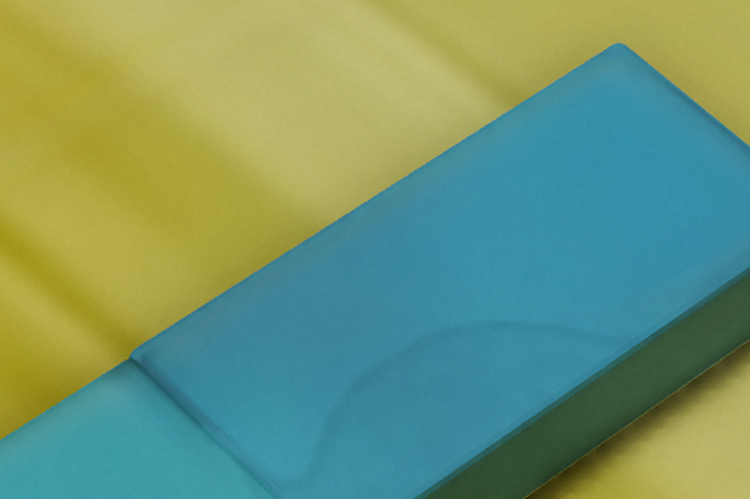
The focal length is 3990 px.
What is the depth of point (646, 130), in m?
0.37
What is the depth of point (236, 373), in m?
0.34
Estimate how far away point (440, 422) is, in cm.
34.2
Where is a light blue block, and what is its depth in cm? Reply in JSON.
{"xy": [665, 236], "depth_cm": 35.8}
